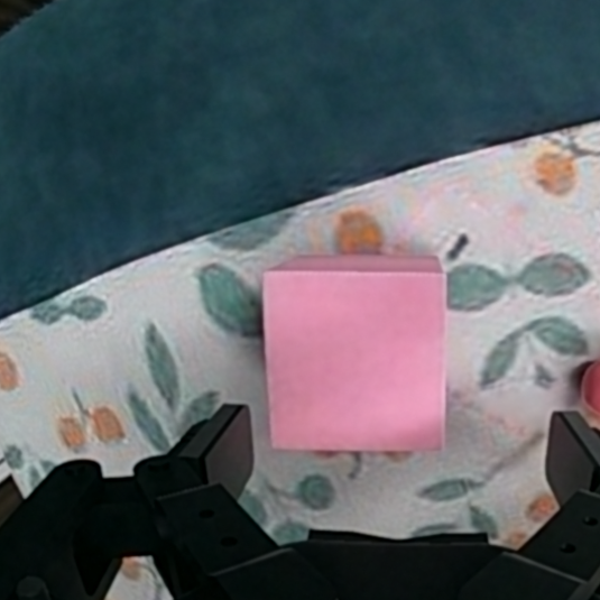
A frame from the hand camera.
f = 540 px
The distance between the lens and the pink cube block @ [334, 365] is 19.8 centimetres.
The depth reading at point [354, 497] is 27.4 centimetres.
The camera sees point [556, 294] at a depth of 23.3 centimetres.
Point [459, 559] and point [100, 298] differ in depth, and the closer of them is point [459, 559].
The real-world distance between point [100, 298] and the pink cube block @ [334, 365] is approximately 15.3 centimetres.
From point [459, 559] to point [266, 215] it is 20.3 centimetres.
